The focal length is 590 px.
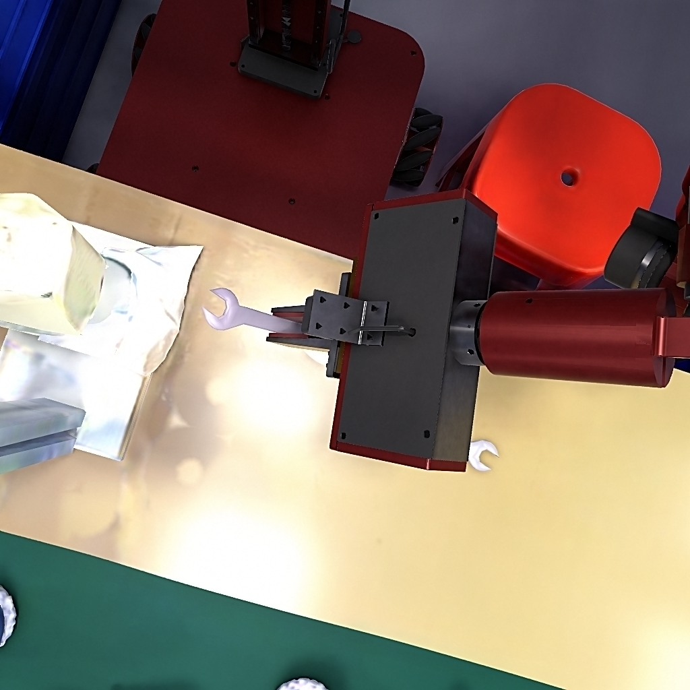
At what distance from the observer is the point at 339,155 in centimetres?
117.3

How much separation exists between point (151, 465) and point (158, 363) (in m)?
0.106

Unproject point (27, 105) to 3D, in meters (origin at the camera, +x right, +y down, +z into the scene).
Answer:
(-0.652, -0.492, 1.212)

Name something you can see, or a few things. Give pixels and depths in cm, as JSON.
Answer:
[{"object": "white crumpled sheet", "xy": [161, 274], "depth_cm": 57.7}, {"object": "steel wrench", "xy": [232, 318], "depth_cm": 39.9}]

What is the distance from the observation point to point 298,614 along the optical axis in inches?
24.02

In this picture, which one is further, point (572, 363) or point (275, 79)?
point (275, 79)

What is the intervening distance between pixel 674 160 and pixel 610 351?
165.3 cm

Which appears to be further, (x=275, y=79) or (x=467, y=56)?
(x=467, y=56)

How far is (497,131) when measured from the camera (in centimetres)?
105.2

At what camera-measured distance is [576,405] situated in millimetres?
664

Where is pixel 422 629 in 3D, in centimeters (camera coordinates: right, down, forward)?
(8.2, 29.9, 62.2)

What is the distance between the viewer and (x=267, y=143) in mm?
1159

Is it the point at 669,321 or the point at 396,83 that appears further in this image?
the point at 396,83

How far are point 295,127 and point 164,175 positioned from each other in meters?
0.273

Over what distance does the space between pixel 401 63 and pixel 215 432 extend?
0.924m

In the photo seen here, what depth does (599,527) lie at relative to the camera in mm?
652

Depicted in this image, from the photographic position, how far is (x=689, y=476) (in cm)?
66.9

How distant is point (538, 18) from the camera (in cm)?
162.8
